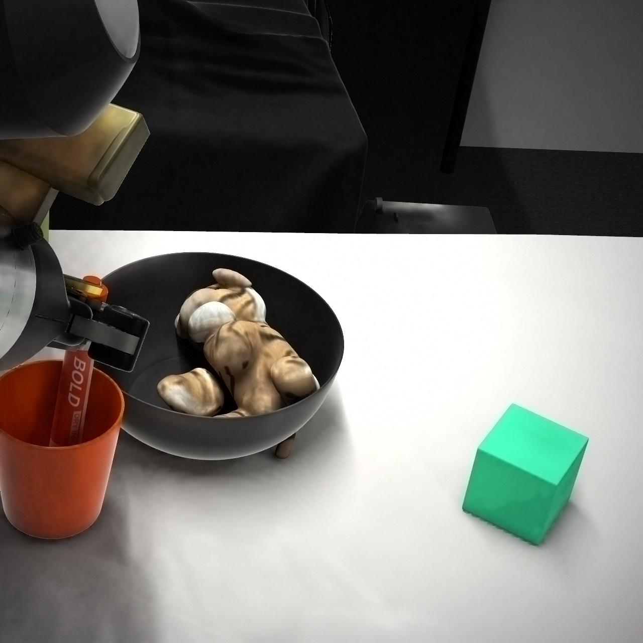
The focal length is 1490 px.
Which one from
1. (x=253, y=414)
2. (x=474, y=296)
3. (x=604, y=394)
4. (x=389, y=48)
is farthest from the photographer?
(x=389, y=48)

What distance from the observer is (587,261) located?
118.2 centimetres

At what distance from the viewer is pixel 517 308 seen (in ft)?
3.668

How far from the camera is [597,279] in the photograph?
116.4 cm

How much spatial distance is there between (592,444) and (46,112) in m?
0.572

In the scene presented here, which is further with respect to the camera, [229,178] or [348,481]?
[229,178]

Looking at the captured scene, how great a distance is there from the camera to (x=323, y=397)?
92.7 centimetres

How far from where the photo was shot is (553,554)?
91.8 centimetres

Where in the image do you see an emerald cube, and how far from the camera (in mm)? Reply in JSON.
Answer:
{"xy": [519, 483], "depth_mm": 903}

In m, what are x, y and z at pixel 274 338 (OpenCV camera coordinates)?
(-0.030, 0.011, 0.950)

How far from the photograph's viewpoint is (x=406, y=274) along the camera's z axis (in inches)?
44.68

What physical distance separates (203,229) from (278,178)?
75 mm

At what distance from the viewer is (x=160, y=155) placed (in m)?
1.165

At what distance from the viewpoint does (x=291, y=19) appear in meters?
1.324

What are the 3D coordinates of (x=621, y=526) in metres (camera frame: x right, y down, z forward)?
(0.190, 0.130, 0.945)

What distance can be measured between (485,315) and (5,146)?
0.528 meters

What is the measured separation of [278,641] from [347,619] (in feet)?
0.148

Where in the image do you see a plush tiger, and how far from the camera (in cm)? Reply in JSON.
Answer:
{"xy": [225, 316], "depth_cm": 95.4}

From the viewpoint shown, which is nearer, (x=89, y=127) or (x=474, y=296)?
(x=89, y=127)
